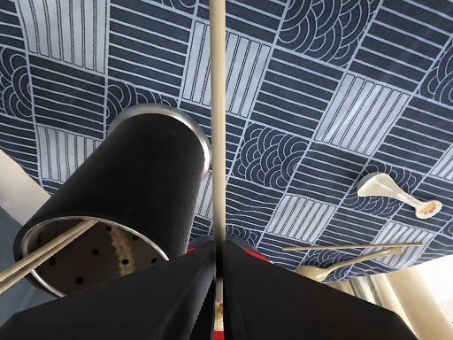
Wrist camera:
how much sideways and how much vertical for the gripper to target the cream spoon at (x=305, y=270)
In cm, please.
12.3 centimetres to the right, then 18.7 centimetres down
The white spoon at (x=367, y=187) is on the left or the right of the end effector?
Right
How far ahead, along the approach direction, is the cream spoon at (x=305, y=270) from the gripper fingers in cm?
About 26.7 centimetres
Would the white spoon at (x=367, y=187) remain out ahead of the end effector after it moves 10 centimetres forward? Write 1 for yes and 0 for no.
1
